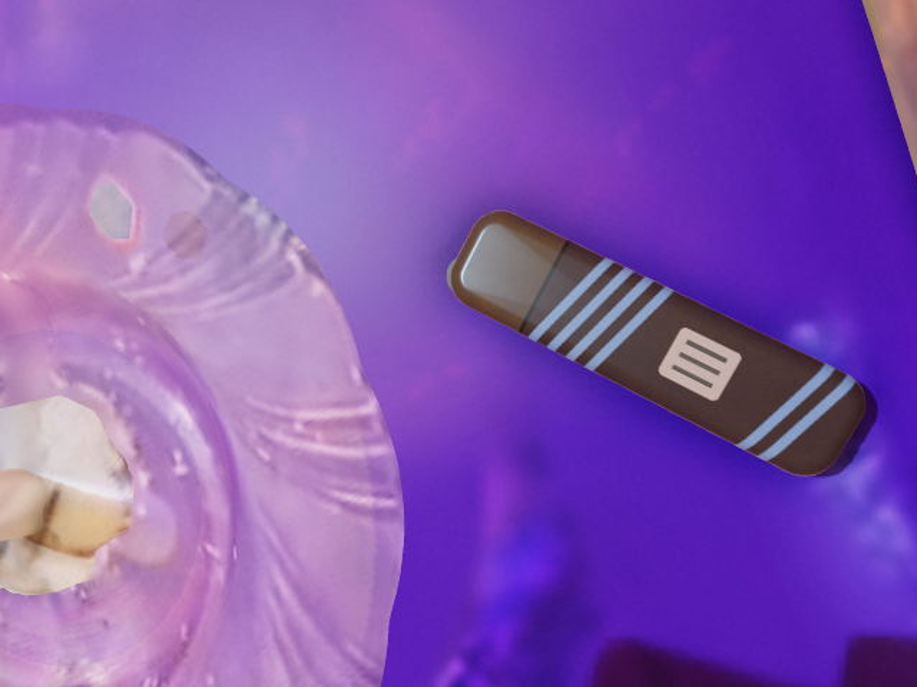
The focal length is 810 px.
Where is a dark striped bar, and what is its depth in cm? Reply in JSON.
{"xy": [536, 262], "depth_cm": 16.2}
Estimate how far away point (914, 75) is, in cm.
14.4
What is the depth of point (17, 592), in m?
0.201
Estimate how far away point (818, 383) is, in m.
0.149
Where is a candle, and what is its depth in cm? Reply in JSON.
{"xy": [48, 489], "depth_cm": 19.4}
